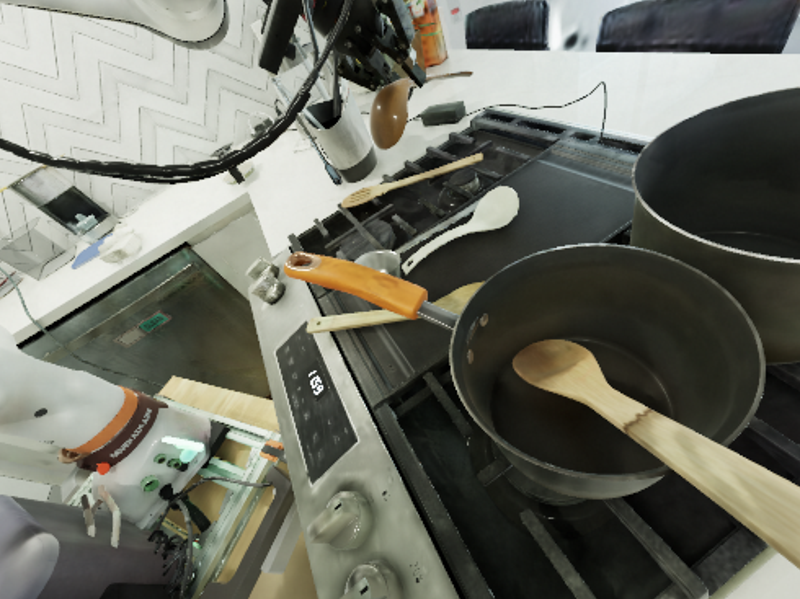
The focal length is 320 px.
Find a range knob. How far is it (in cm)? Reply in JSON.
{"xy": [338, 514], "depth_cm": 28.8}
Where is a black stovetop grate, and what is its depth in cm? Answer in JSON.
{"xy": [533, 136], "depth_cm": 58.5}
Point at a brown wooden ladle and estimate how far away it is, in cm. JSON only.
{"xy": [391, 100], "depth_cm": 41.7}
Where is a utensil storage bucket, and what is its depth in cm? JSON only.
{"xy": [346, 150], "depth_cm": 72.0}
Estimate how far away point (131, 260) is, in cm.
100.7
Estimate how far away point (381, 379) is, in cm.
37.4
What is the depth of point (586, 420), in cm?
27.0
